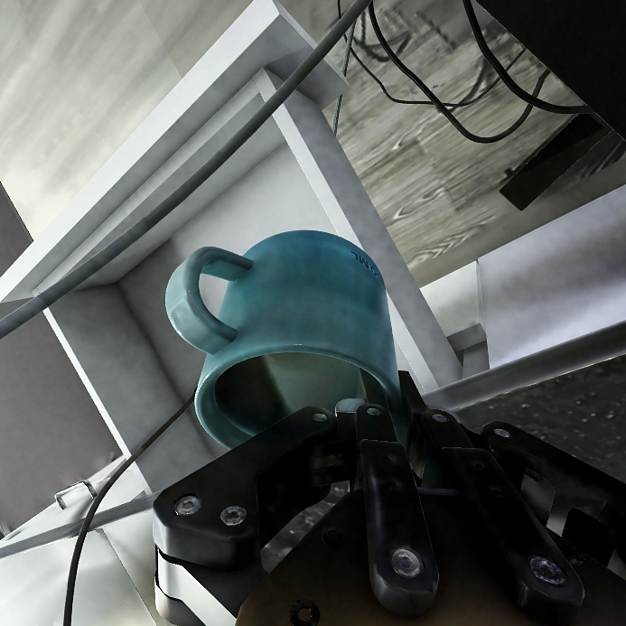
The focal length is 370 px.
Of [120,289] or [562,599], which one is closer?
[562,599]

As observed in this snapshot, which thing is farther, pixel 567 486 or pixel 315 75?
pixel 315 75

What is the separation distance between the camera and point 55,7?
1292mm

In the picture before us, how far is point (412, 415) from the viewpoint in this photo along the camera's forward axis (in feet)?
0.431

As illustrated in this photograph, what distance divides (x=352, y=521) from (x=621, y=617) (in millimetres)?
50

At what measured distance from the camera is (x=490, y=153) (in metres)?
0.888

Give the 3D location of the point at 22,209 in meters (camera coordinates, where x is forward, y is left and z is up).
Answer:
(1.611, 1.246, 0.446)

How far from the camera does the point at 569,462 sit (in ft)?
0.341

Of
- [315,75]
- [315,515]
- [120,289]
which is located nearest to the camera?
[315,515]

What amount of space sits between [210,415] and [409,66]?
104.5 cm

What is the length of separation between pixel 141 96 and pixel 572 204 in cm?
133.2

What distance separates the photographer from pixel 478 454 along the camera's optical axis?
0.098 metres

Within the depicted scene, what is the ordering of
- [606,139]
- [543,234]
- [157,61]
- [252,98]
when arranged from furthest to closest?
[157,61]
[606,139]
[543,234]
[252,98]

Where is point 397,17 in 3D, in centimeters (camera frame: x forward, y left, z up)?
(89.6, -21.0, 73.0)

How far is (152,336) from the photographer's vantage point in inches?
20.07

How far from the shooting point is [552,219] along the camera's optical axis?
2.861 ft

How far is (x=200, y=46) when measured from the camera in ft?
3.664

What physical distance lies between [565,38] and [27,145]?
6.219 ft

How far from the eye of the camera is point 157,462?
45.3cm

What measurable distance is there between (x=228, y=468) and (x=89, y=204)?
1.065 feet

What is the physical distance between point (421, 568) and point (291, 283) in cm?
10.2

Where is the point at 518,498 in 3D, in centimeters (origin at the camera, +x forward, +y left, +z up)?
(8.4, -4.6, -4.2)

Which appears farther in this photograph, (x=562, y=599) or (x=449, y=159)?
(x=449, y=159)
